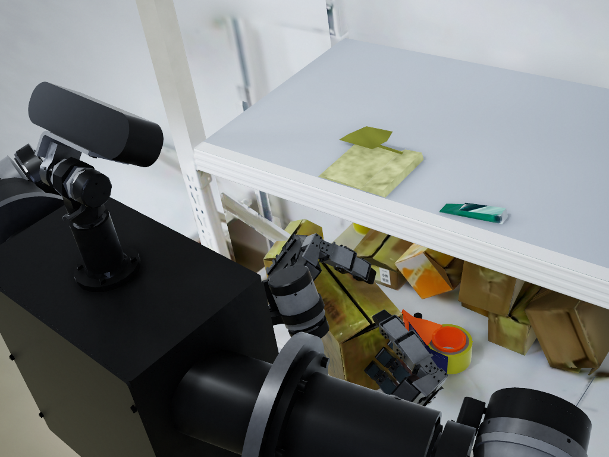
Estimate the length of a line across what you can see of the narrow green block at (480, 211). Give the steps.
Physical size ≈ 9.7 cm
Edges: (444, 205), (507, 216)
Size in the image = √((507 - 444)² + (216 - 205)²) = 64 px
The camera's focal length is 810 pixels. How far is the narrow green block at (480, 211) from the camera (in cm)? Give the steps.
Depth = focal length · physical size / size in the image = 810 · 9.7 / 64 = 122.8 cm
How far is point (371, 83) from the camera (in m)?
1.597
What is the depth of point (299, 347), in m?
0.734
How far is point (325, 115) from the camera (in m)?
1.522
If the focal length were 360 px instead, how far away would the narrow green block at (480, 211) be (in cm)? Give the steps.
Depth = focal length · physical size / size in the image = 360 · 9.7 / 64 = 54.6 cm
